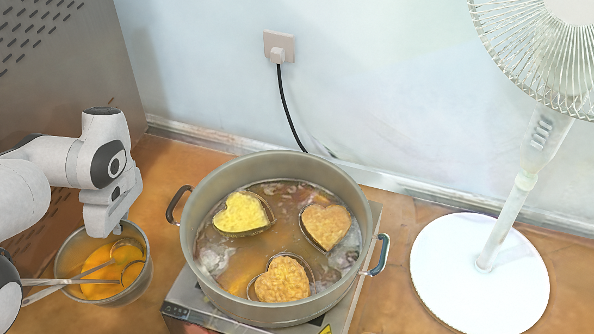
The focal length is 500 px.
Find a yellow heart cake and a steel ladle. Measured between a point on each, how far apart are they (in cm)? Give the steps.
Yellow heart cake: pixel (240, 214), depth ~ 122.9 cm
Steel ladle: pixel (133, 241), depth ~ 118.0 cm
Difference across the image ~ 24.8 cm
Depth difference = 122.9 - 118.0 = 4.9 cm
Straight-line distance = sqrt(difference across the image**2 + depth difference**2) = sqrt(24.8**2 + 4.9**2) = 25.3 cm
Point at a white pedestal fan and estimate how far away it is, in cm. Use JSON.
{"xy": [505, 274], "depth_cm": 140.4}
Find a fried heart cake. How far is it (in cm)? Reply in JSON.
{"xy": [330, 221], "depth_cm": 124.0}
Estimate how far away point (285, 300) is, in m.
1.085
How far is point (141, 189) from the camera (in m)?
1.194
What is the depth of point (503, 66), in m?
0.849
